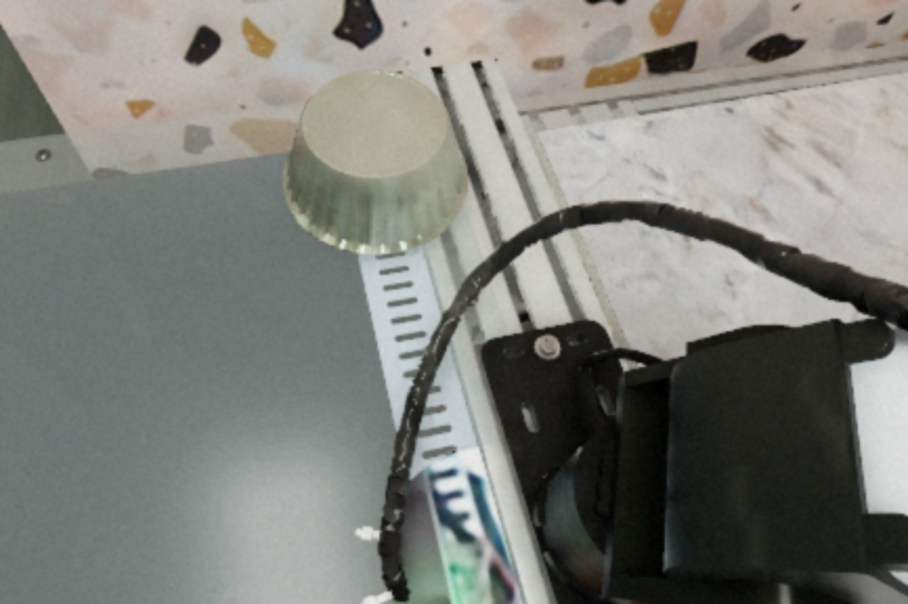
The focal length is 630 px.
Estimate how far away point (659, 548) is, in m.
0.214
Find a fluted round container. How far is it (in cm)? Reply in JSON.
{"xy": [353, 191], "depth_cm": 34.3}
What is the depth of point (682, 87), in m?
0.504
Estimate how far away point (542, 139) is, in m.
0.424
